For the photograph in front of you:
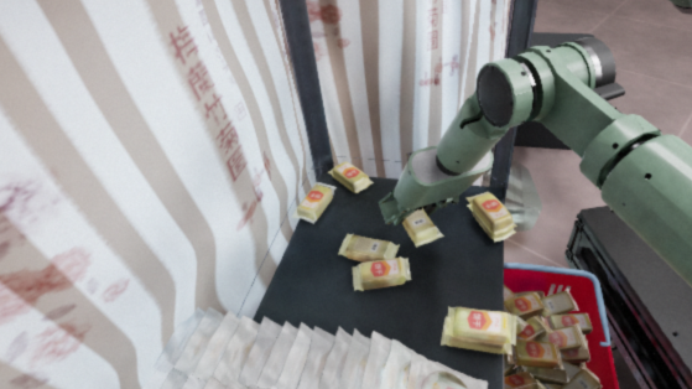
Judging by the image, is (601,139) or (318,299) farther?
(318,299)

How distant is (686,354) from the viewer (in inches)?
23.07

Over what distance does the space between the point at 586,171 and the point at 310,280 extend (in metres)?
0.474

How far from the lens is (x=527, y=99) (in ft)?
1.090

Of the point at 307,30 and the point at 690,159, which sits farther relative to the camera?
the point at 307,30

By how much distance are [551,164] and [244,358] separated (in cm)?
126.7

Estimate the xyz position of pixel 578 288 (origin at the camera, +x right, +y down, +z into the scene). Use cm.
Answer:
(42.6, 17.1, 78.4)

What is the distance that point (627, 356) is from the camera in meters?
0.717

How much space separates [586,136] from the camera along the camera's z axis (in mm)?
320

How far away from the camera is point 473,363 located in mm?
565

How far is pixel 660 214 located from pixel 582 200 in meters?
1.207

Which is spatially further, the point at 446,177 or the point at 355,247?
the point at 355,247

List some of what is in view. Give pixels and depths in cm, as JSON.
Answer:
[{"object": "yellow snack packet", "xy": [414, 224], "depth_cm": 64.2}, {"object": "red basket", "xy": [537, 274], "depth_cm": 79.6}]

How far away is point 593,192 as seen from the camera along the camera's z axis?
1.345 metres

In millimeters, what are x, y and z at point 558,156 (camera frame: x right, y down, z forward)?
(744, -131, 1491)

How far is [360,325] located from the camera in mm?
627

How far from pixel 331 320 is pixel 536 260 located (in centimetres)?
76.8

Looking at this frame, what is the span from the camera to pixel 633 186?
0.872ft
